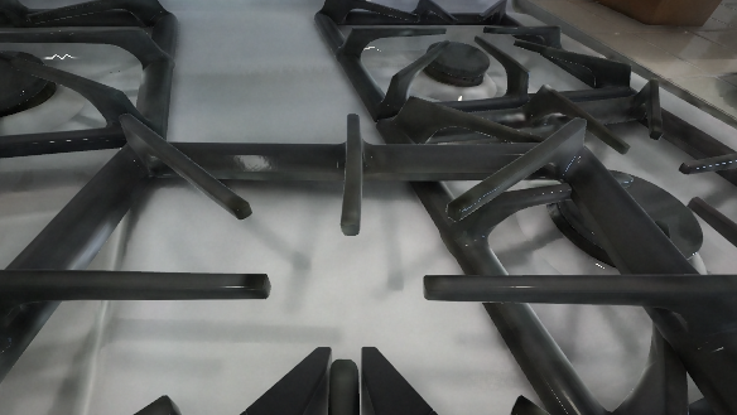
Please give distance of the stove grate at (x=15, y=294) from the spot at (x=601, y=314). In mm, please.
250
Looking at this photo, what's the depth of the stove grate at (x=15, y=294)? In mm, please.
96
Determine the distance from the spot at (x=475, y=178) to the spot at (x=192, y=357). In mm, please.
157
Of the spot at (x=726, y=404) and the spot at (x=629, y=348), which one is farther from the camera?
spot at (x=629, y=348)
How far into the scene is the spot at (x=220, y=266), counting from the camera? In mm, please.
156
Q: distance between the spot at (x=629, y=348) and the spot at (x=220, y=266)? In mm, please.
208
